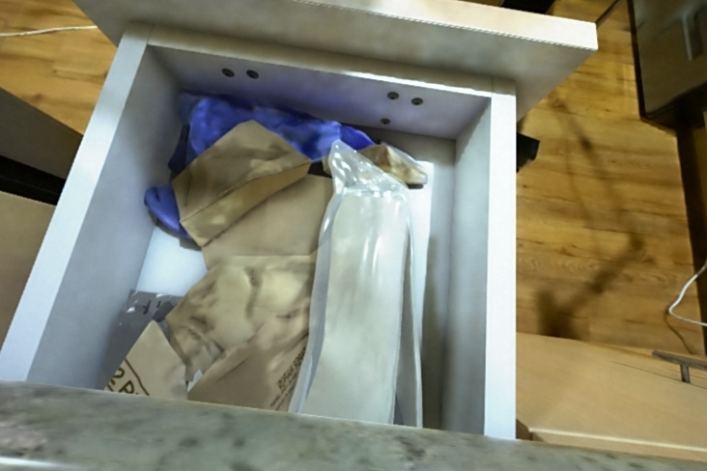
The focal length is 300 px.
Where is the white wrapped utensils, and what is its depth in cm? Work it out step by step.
Pixel: (365, 277)
Edges: (314, 275), (402, 288)
Apparent size = sqrt((402 - 314)^2 + (288 - 275)^2) = 89 px
Real size ≈ 5.3 cm
Distance = focal length * real size / apparent size = 300 * 5.3 / 89 = 17.9 cm
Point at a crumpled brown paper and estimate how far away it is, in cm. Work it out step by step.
Pixel: (248, 213)
Edges: (177, 176), (284, 311)
Apparent size = sqrt((284 - 177)^2 + (311 - 176)^2) = 172 px
Real size ≈ 11.1 cm
Distance = focal length * real size / apparent size = 300 * 11.1 / 172 = 19.4 cm
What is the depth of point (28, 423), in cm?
7.3
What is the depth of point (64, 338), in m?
0.152
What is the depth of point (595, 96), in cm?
113.2
